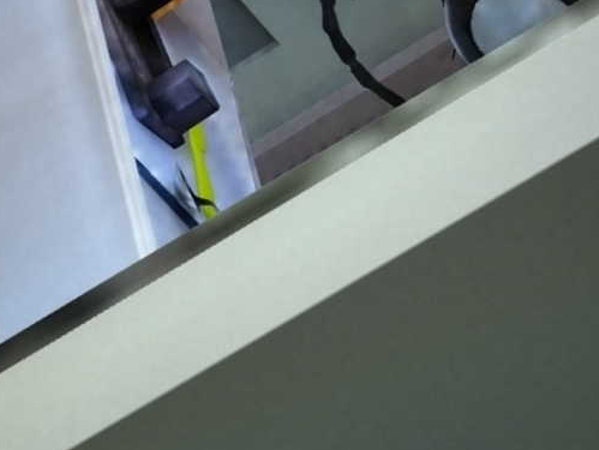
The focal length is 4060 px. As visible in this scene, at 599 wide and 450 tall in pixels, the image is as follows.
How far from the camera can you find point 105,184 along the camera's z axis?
211.5cm

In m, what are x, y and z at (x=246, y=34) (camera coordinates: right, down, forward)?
(-0.050, -0.181, 3.845)

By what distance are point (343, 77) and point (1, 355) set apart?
224.3cm

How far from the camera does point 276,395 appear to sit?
1.59 meters

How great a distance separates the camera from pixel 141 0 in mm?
2916

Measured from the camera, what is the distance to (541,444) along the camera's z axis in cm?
164.4

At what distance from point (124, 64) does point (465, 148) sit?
131.1 cm

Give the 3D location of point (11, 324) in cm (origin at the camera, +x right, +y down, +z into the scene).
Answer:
(-14.9, 5.1, 209.3)

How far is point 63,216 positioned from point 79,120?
0.209 feet

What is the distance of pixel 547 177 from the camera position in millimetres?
1544

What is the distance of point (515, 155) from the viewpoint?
155.4cm

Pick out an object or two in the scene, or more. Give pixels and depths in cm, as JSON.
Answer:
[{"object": "black holder", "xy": [148, 72], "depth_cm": 290.4}]

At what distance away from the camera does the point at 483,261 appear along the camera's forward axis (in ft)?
5.14

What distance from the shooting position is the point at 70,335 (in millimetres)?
1632

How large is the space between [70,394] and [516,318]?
180 millimetres
